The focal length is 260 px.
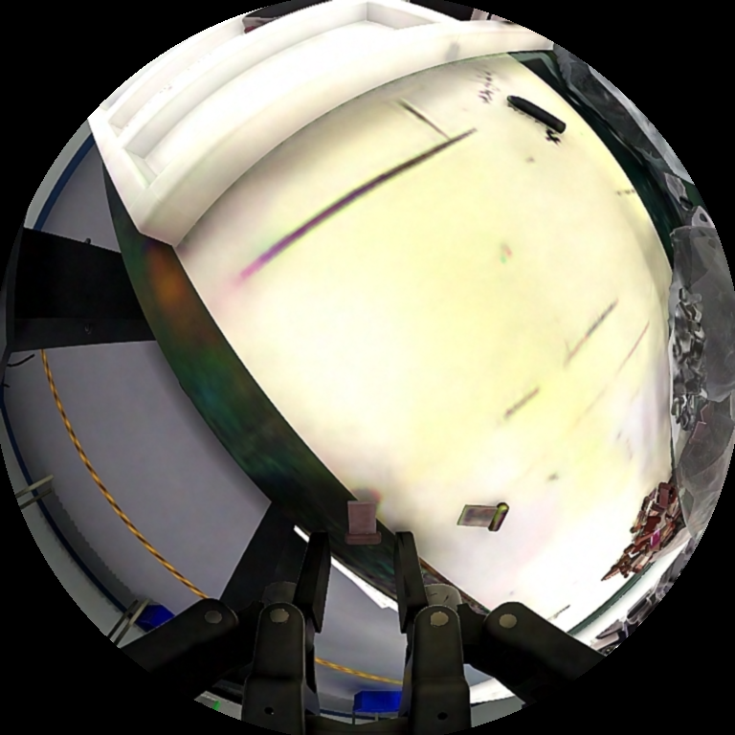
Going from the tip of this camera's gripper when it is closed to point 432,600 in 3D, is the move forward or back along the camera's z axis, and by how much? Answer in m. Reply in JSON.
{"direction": "back", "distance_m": 0.036}

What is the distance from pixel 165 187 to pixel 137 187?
0.019 m

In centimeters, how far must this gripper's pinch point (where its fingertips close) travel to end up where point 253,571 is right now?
66.7

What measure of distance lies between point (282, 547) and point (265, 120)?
80.6 centimetres

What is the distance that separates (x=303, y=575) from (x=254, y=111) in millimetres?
150

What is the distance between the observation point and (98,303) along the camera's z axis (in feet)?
0.772

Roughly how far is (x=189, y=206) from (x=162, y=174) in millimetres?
17

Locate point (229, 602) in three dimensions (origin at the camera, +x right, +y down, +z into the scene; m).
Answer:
(-0.325, 0.552, 0.364)

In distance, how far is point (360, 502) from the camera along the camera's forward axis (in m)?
0.085

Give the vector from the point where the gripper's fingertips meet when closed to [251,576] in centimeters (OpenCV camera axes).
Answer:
(-29.4, 45.8, 37.0)

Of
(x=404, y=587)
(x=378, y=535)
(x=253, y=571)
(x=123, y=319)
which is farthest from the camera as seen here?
(x=253, y=571)

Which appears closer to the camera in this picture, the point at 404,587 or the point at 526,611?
the point at 526,611

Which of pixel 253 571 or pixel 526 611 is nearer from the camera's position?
pixel 526 611

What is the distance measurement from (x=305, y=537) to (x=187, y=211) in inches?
26.17

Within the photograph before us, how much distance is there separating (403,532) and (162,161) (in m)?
0.189

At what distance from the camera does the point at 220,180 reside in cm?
6.5

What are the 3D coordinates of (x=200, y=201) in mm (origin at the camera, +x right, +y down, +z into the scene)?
(-60, -60, 66)

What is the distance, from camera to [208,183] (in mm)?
62

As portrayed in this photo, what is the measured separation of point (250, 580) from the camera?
44.5cm

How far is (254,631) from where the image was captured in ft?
0.128

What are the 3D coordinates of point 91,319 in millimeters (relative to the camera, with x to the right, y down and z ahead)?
(-415, -73, 223)

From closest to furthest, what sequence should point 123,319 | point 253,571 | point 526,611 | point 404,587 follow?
point 526,611 → point 404,587 → point 123,319 → point 253,571

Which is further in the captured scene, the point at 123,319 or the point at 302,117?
the point at 123,319

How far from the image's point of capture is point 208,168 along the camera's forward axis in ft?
0.184

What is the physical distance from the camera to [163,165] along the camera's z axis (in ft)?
0.204

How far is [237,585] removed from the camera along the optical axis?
42.5 cm

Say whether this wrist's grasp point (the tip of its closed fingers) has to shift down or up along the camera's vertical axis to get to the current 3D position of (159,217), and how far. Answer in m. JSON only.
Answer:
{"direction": "up", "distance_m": 0.125}
